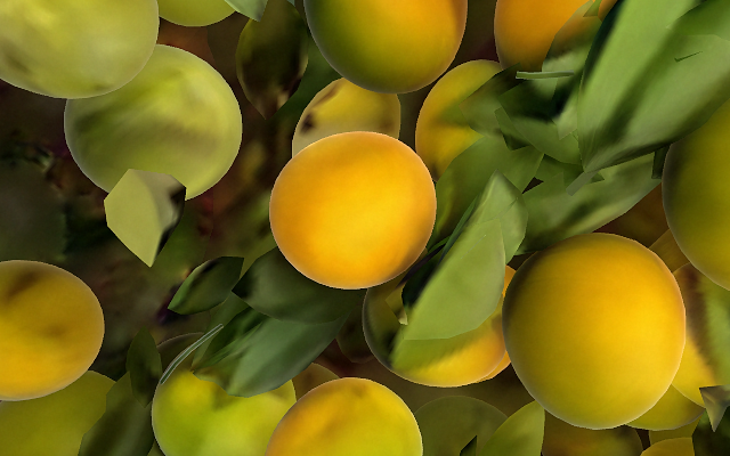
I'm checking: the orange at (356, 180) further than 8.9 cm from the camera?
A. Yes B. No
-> A
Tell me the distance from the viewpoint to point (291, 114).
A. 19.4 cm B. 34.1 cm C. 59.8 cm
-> B
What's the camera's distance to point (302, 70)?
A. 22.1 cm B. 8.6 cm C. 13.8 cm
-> A
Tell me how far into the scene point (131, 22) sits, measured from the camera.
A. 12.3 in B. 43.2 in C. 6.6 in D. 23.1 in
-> C
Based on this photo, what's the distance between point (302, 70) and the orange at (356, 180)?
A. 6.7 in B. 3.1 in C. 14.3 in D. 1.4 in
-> B
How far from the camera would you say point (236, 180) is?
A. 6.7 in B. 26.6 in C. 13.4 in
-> C
